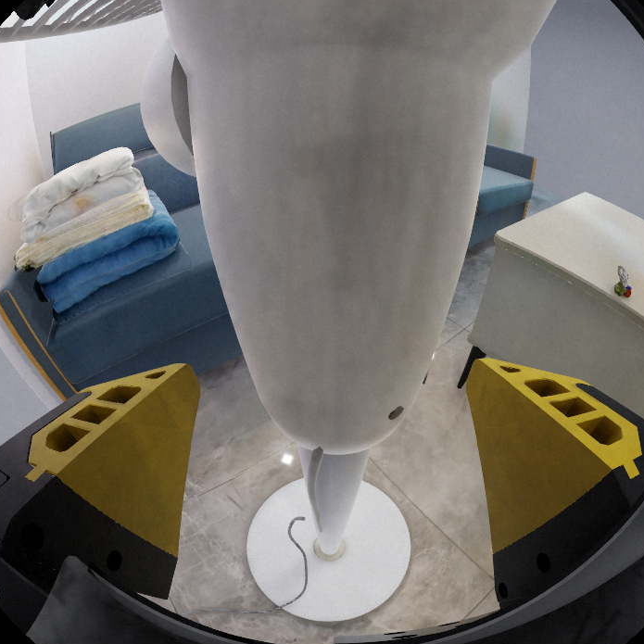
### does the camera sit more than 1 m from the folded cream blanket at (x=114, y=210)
no

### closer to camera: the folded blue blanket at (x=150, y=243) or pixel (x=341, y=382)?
The nearer one is pixel (x=341, y=382).

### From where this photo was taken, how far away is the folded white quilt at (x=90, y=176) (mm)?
I'd estimate 445 mm.

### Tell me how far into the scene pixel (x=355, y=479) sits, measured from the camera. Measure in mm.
I'd estimate 149 mm.

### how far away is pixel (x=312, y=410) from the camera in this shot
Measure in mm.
Around 75 mm.

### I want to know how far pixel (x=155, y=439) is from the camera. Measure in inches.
It's about 2.8 in away.

